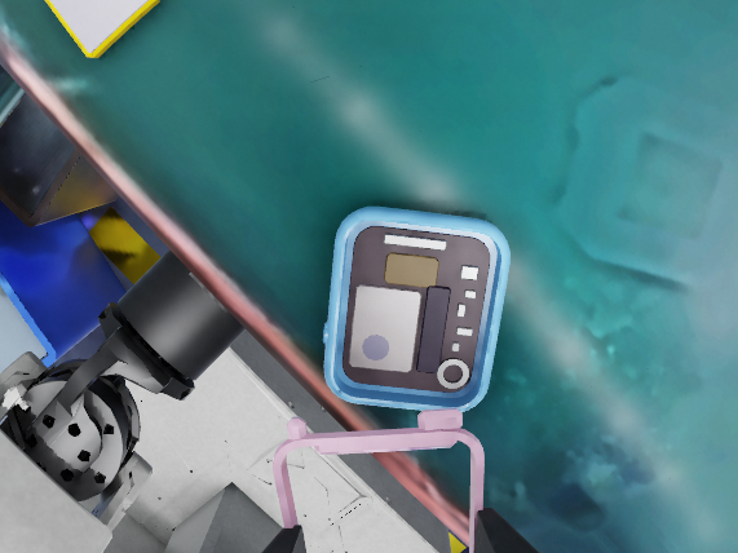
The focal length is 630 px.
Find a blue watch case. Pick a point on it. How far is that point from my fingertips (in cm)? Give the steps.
Where the fingertips would meet: at (389, 544), depth ≈ 11.1 cm
Blue watch case: at (410, 337), depth ≈ 14.6 cm
Ahead = object depth - fingertip depth = 14.6 - 11.1 = 3.5 cm
Right of the fingertips ≈ 0.5 cm
Down from the fingertips ≈ -3.8 cm
Distance = √(ahead² + right² + down²) = √(3.5² + 0.5² + (-3.8)²) = 5.2 cm
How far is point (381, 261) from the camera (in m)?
0.141
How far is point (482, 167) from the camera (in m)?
0.140
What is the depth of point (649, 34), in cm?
12.8
